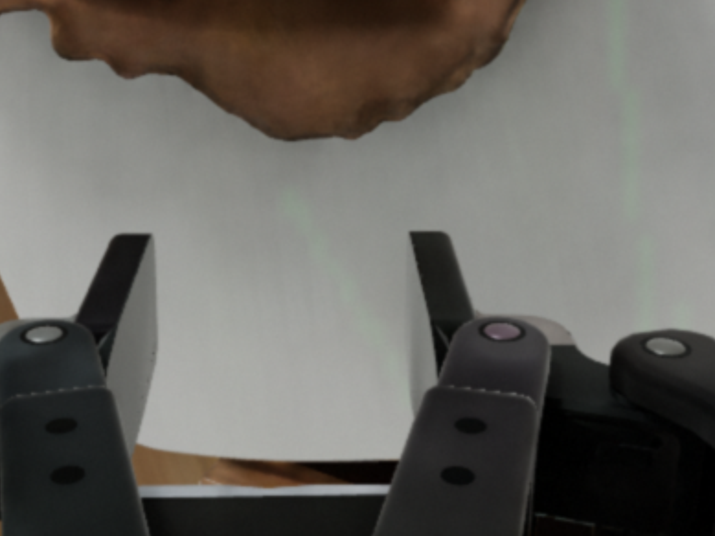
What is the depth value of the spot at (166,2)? It's 39.2 cm away.
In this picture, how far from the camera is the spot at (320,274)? Its depth is about 45.5 cm.
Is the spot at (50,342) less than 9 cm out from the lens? no
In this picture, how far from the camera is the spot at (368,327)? Maybe 45.6 cm.
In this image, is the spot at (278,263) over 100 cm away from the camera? no
